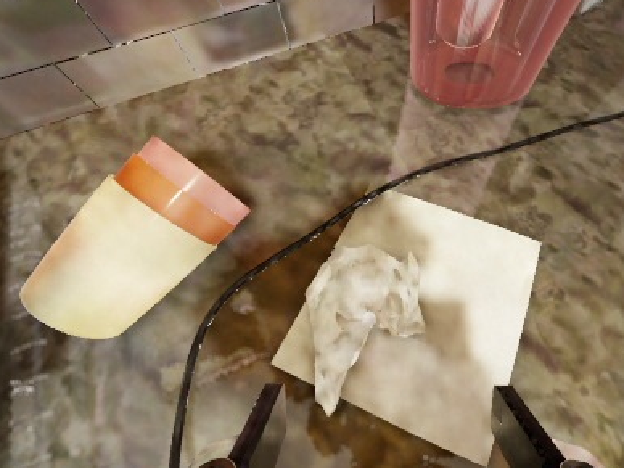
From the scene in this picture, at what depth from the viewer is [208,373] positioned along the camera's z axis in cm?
22.6

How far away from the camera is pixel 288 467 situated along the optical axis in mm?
191

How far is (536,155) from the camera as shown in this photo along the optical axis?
238mm

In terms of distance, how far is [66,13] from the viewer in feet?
0.954

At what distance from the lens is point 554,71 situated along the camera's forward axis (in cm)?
27.1

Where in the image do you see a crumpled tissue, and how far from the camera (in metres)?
(351, 287), 0.191 metres

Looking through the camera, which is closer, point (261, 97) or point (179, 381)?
point (179, 381)

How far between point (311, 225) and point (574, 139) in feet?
0.815

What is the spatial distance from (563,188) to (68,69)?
0.439 meters

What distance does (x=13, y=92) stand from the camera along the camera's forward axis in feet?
1.091

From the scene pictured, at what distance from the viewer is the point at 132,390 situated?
0.766ft

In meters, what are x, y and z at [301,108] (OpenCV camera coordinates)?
(-0.003, -0.122, 0.313)

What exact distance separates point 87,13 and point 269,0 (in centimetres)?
14.3

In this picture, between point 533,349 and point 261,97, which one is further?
point 261,97

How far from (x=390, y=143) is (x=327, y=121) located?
0.065 meters

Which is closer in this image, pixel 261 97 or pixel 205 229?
pixel 205 229

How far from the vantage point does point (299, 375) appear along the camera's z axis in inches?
8.19

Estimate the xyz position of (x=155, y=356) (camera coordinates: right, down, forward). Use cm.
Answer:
(-10.1, 8.5, 24.0)
